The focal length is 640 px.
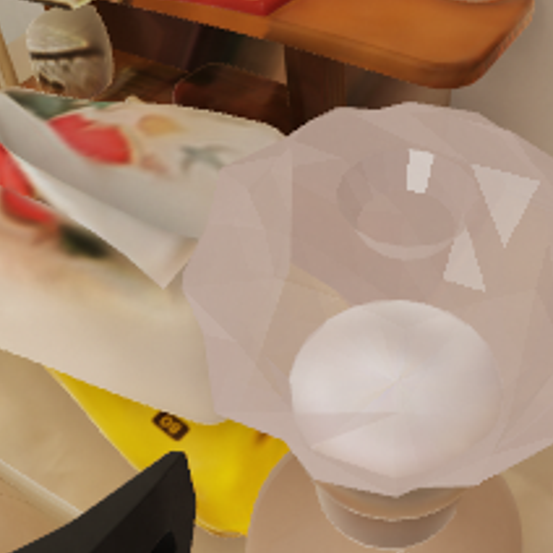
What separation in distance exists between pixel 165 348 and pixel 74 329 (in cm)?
4.0

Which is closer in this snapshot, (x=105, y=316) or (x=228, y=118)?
(x=105, y=316)

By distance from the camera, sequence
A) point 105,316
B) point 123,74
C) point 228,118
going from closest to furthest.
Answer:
point 105,316, point 228,118, point 123,74

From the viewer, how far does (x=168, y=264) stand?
0.595ft

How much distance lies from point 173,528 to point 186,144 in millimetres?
151

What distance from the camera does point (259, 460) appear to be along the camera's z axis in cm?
23.8

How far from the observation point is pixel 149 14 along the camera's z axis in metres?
0.474

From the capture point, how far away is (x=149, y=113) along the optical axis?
236 mm

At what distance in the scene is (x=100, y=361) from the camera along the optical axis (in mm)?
225

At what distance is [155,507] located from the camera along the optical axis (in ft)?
0.311

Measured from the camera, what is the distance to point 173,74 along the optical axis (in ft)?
1.628

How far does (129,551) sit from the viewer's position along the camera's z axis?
0.084 meters

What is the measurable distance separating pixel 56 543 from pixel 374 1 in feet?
0.887

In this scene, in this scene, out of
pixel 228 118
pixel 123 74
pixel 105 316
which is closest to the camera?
pixel 105 316

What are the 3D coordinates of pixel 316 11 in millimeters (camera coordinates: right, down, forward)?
(16, -120, 275)

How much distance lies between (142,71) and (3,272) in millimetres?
345

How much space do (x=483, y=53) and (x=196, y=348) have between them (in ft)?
0.535

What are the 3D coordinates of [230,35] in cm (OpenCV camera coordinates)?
(-3.6, -17.1, 43.5)

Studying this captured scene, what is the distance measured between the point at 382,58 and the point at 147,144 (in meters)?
0.102

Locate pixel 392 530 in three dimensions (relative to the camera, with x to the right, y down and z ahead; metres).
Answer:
(0.018, 0.041, 0.097)

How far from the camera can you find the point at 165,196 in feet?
0.684

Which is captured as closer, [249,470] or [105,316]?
[105,316]
